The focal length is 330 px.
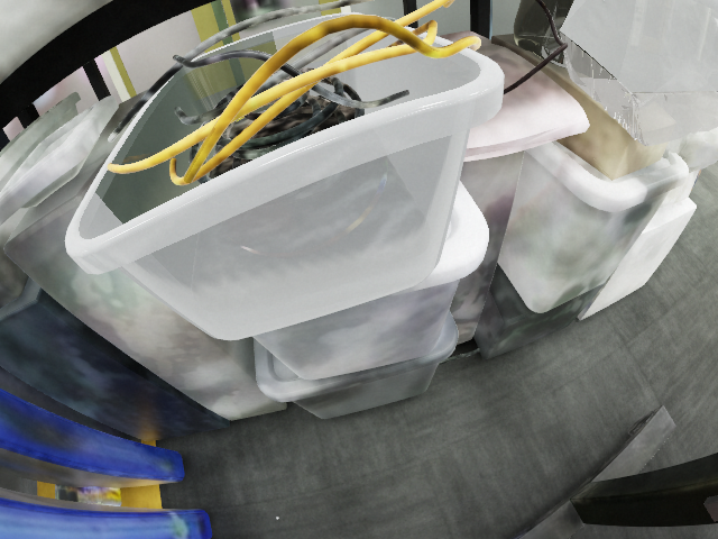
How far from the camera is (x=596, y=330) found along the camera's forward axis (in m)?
0.69

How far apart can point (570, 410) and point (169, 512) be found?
2.834 feet

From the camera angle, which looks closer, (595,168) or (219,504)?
(595,168)

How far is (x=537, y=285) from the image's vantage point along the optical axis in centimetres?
47.4

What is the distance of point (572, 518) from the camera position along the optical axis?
1.272 feet

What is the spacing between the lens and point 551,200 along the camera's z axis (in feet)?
1.22

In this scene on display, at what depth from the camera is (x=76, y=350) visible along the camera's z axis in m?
0.33

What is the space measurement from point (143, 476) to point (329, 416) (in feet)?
1.37

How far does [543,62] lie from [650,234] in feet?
1.77

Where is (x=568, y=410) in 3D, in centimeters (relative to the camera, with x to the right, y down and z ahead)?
(47.4, 31.9, 59.0)

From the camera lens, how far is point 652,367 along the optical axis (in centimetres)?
58.9

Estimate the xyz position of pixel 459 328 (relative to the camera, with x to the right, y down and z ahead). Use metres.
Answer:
(0.214, 0.126, 0.669)

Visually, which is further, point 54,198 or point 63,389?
point 63,389

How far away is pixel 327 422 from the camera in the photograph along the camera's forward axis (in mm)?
667

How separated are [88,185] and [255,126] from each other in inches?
7.83

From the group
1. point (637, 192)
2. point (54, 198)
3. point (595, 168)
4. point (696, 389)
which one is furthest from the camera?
point (696, 389)

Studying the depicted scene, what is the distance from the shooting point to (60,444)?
28.0cm

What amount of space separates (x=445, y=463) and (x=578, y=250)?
48.4 centimetres

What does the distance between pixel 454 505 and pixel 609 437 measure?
1.279 feet

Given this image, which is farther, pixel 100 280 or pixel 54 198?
pixel 100 280

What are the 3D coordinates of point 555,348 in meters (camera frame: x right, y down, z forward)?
(0.483, 0.194, 0.688)

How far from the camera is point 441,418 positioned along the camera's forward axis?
639 mm

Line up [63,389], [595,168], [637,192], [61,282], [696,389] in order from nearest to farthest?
[61,282] → [637,192] → [595,168] → [63,389] → [696,389]
